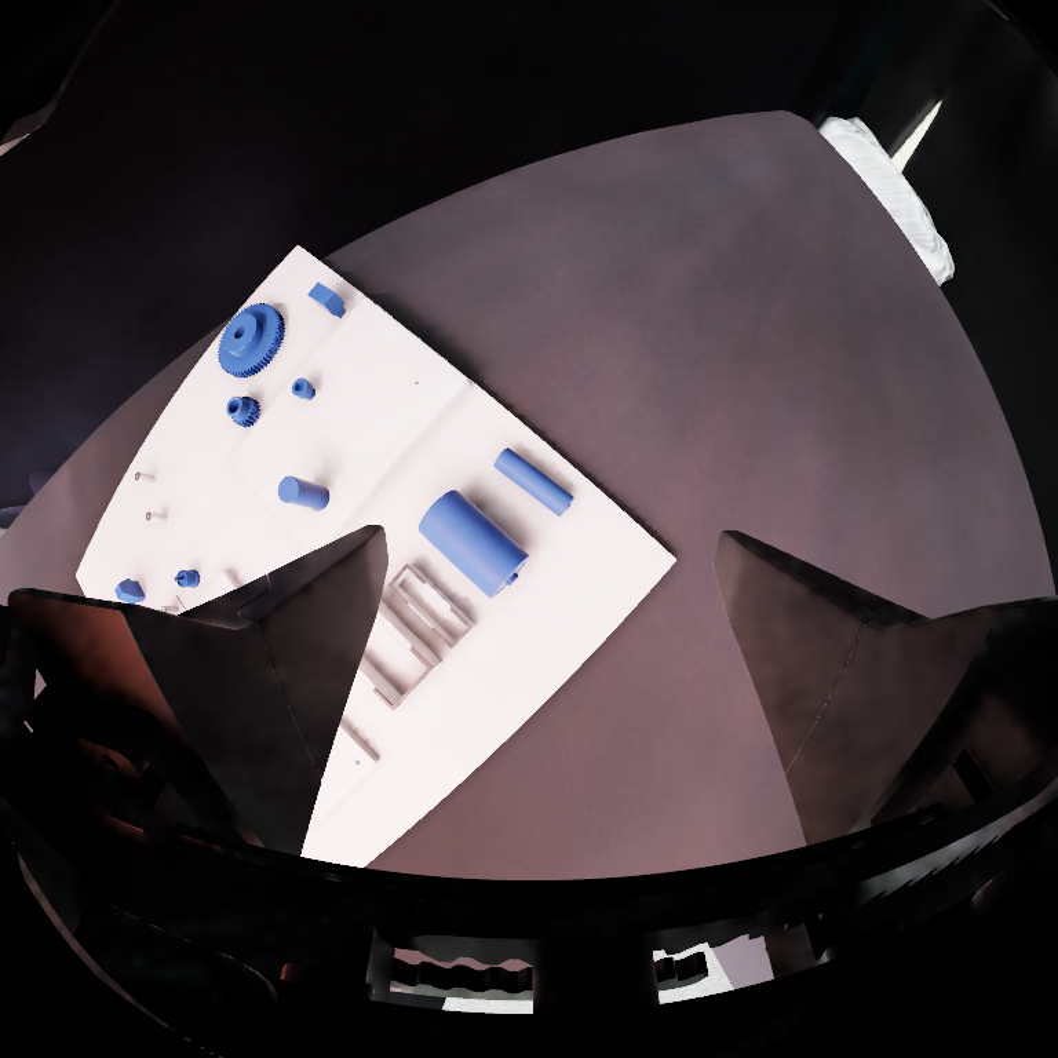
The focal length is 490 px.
Query: Range to the thin blue cylinder @ (520, 469)? Report lengths in mm. Format: JSON
Result: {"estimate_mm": 278}
Query: Range to the short blue cylinder @ (305, 493)? Report lengths in mm. Format: JSON
Result: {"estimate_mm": 264}
Query: Range to the large blue cylinder @ (478, 561)? Report lengths in mm. Format: JSON
Result: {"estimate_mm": 259}
Query: With the gripper opened to 70 millimeters, will the large blue cylinder @ (478, 561) fit between the fingers? Format: JSON
Result: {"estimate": true}
Query: How long is the large blue cylinder @ (478, 561) in reality? Report lengths in mm. Format: JSON
Result: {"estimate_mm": 61}
